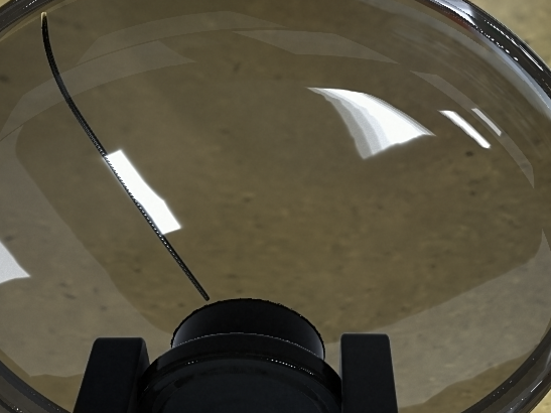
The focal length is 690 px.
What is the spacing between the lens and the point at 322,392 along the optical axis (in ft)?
0.314

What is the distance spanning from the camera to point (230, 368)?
0.094 m

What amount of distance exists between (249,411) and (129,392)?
0.017 metres

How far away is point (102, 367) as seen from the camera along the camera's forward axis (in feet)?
0.322

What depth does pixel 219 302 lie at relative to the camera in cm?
10.5

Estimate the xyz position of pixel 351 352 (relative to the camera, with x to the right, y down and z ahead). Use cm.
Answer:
(1.1, 2.1, 9.8)

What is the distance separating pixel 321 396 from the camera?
0.316 ft

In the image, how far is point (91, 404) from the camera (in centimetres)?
9.3

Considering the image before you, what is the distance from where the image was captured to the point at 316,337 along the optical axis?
0.354ft

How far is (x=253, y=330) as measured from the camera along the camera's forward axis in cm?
10.0

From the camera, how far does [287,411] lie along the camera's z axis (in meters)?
0.099

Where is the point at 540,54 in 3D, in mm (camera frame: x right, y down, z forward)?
(67, -38, 171)

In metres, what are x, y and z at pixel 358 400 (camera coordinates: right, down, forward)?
(0.011, 0.026, 0.092)

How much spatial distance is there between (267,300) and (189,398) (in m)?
0.018
